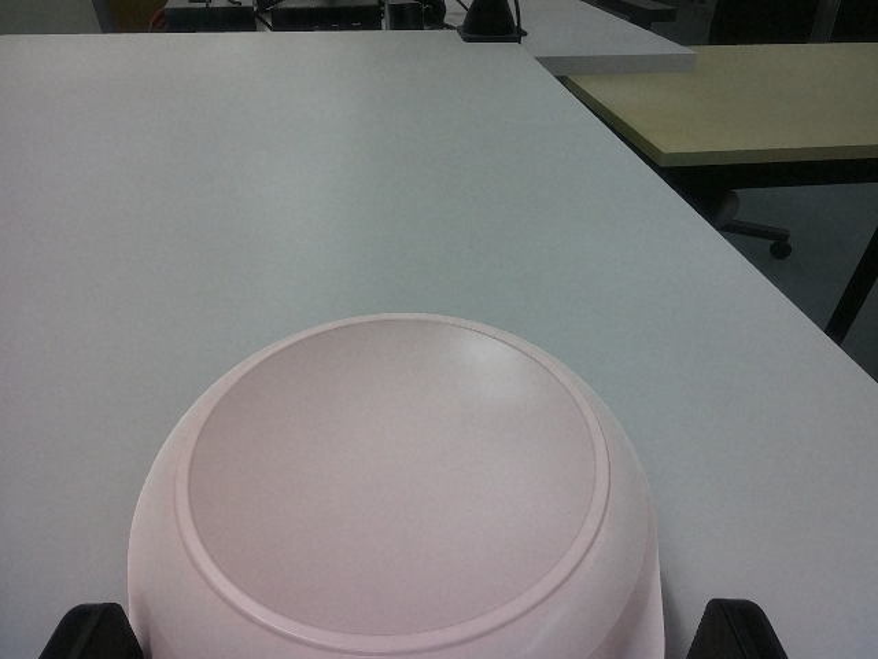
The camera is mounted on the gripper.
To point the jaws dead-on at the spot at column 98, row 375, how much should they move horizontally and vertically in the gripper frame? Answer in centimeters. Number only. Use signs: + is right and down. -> [-11.1, 2.6]
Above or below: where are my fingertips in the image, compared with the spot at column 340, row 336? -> below
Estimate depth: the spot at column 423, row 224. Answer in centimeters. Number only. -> 28.4
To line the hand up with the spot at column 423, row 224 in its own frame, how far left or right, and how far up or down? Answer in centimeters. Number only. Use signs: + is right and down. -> [-0.4, 1.5]
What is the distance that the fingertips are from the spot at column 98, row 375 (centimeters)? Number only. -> 14.6
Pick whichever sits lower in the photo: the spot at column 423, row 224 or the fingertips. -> the fingertips
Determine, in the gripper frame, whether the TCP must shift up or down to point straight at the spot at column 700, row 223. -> down
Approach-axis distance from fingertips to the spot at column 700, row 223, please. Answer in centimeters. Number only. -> 20.8
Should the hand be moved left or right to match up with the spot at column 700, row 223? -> right
